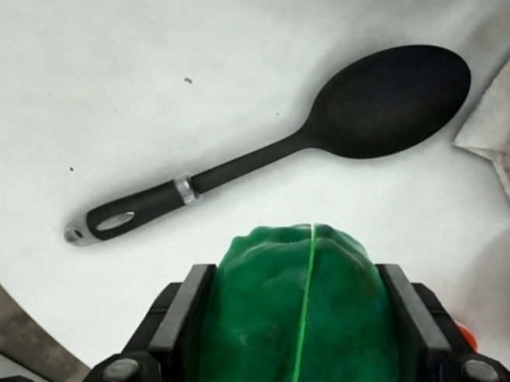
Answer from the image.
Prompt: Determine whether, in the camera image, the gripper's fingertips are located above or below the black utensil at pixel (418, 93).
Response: Below

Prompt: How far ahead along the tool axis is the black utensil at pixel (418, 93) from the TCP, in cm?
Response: Roughly 17.7 cm

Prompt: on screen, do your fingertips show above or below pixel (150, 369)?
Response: Above

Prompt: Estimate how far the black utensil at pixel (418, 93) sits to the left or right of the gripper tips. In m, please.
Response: Right by 0.094 m

